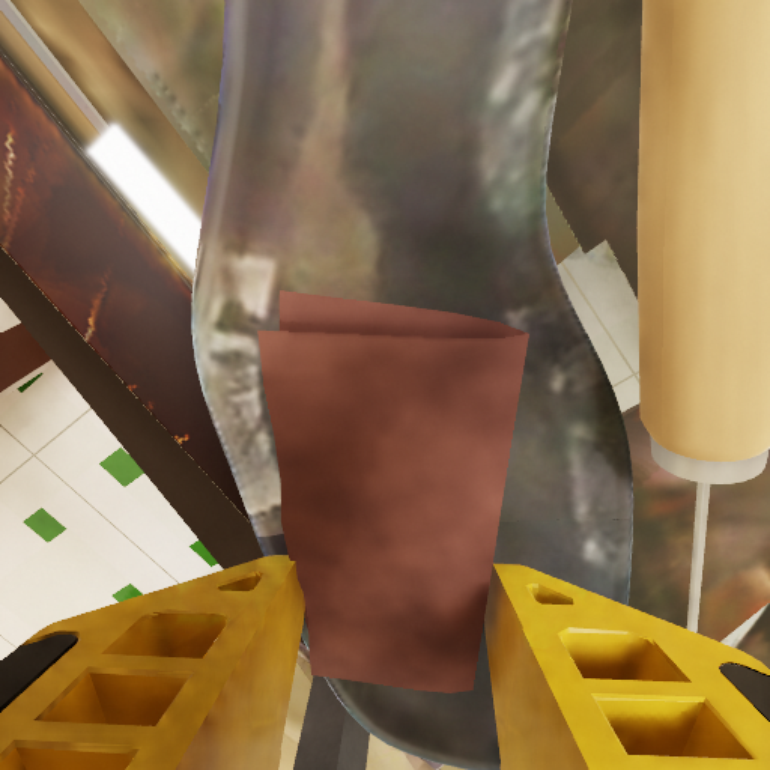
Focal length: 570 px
The red brown sandpaper measures 1.2 inches across.
